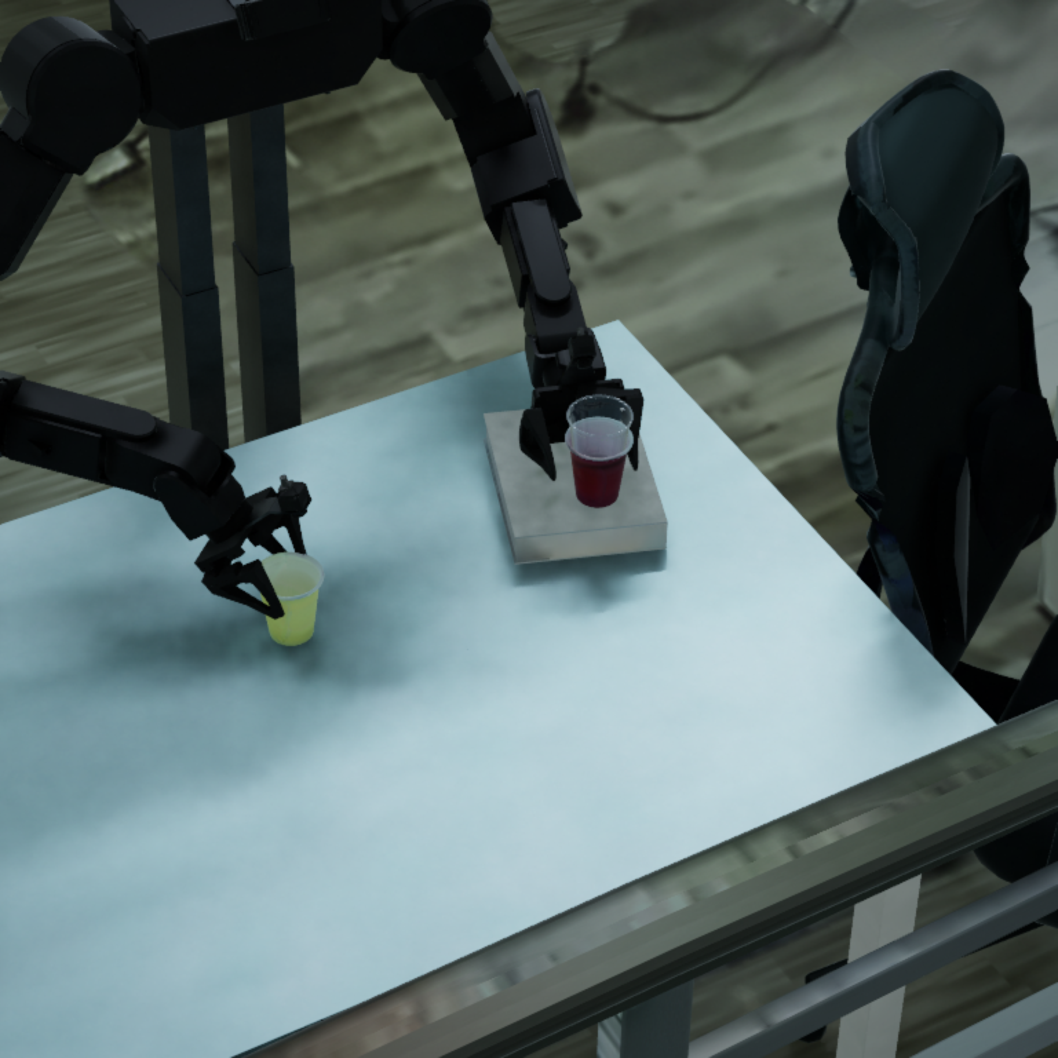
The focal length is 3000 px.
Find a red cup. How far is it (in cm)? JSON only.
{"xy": [594, 493], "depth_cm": 327.6}
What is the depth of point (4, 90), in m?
3.066
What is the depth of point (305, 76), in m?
3.133
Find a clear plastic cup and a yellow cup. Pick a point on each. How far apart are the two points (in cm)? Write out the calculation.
Clear plastic cup: at (591, 411), depth ≈ 327.2 cm
Yellow cup: at (294, 575), depth ≈ 318.1 cm
Gap in the image plane ≈ 36.4 cm
Depth gap = 327.2 − 318.1 = 9.1 cm
Distance = √(gap in the image plane² + depth gap²) = √(36.4² + 9.1²) = 37.5 cm
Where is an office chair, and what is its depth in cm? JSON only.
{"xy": [971, 449], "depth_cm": 343.8}
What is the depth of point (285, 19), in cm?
300.0
